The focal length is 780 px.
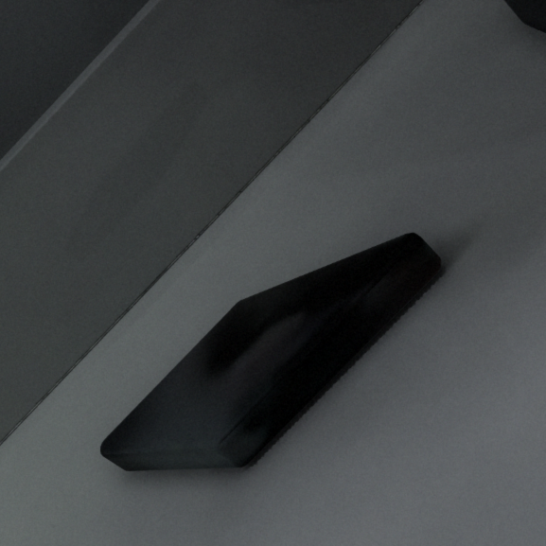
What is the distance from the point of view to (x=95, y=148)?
0.409 m

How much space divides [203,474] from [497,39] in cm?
22.7

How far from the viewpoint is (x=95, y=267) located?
43.2 cm

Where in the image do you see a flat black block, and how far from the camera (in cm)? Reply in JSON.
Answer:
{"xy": [269, 353], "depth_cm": 28.3}

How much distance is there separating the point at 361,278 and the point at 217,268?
0.143 m

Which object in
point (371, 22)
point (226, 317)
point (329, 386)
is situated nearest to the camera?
point (329, 386)

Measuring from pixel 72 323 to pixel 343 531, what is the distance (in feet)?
0.832

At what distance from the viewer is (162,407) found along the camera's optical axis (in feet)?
1.025

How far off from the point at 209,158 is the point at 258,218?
0.050m

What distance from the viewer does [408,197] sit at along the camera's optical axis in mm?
319

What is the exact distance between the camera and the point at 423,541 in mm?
208

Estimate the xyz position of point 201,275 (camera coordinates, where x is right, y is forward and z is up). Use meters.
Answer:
(-0.038, 0.409, -0.001)

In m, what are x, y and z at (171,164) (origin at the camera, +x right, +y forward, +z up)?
(-0.055, 0.424, 0.059)

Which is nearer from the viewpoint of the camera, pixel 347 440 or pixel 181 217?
pixel 347 440

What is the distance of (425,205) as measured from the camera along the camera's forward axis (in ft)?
1.005

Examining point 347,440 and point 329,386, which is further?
point 329,386

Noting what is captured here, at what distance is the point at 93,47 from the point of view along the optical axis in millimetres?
408

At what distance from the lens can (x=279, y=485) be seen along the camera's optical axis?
26.2 cm
